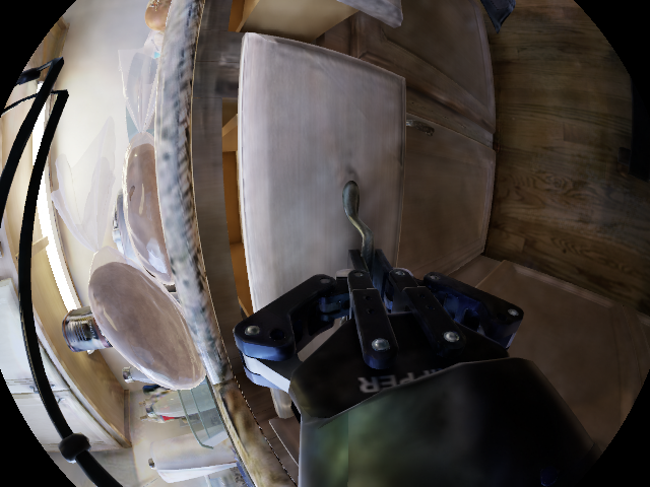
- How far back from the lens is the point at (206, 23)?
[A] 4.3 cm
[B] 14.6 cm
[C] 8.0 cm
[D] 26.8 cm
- B
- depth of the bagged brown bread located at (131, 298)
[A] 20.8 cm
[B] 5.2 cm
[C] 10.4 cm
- A
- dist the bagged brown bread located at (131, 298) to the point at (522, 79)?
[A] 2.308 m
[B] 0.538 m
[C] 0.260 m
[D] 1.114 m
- D
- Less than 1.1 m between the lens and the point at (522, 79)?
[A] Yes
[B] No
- A
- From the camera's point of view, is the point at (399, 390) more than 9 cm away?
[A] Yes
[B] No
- B
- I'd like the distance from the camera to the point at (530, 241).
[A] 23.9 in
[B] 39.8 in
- A
